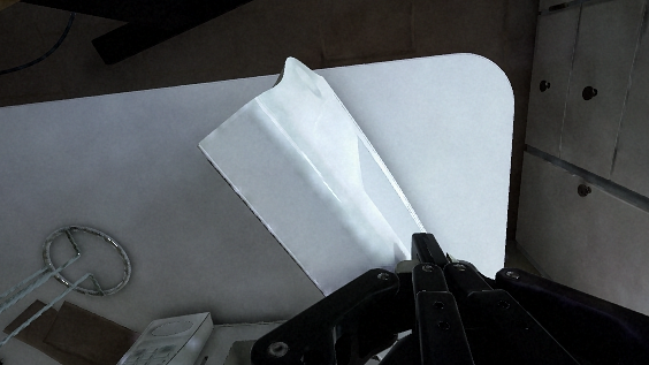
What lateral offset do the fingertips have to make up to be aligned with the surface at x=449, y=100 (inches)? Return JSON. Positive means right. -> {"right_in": 3.5}
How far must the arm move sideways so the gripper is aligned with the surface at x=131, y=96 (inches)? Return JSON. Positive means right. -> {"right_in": -13.2}
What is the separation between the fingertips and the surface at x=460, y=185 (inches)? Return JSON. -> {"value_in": 12.7}
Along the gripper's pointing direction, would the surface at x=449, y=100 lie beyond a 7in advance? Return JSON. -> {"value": true}
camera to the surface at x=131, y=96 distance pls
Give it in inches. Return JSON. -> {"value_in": 16.1}
